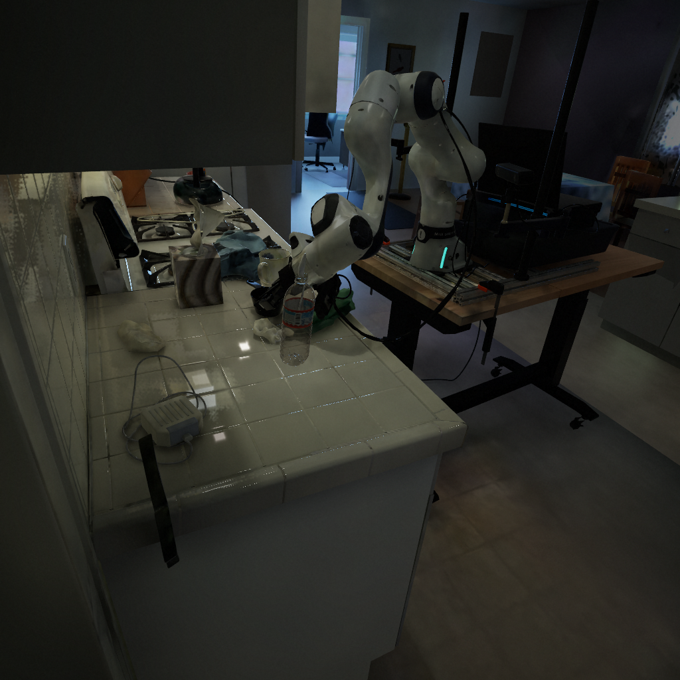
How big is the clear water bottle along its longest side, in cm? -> 19.1
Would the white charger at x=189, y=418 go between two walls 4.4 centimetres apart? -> No.
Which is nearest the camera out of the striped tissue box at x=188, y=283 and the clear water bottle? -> clear water bottle
